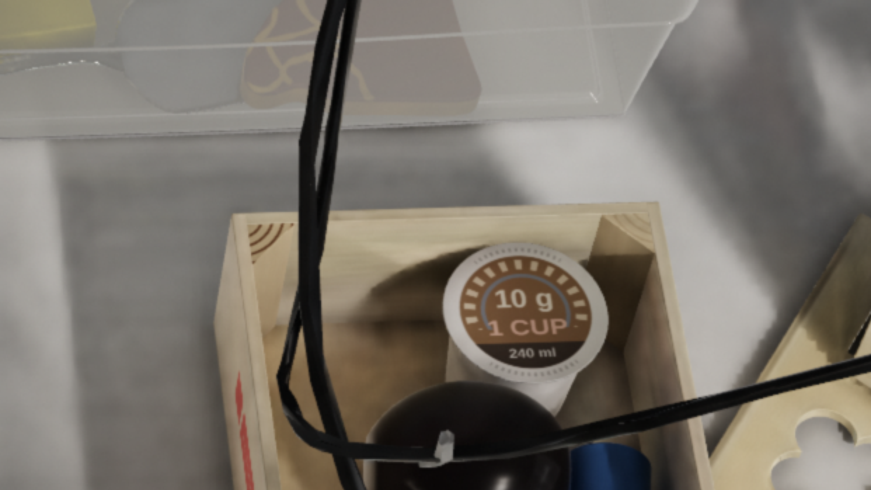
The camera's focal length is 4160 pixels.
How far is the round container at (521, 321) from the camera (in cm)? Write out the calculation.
True size ≈ 5.0 cm
Edges: (443, 296), (601, 348)
Size in the image = sqrt((601 - 443)^2 + (348 - 296)^2) = 166 px
Depth = focal length * true size / size in the image = 4160 * 5.0 / 166 = 125.3 cm
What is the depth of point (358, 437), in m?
1.276
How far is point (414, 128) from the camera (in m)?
1.345
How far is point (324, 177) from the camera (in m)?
1.117
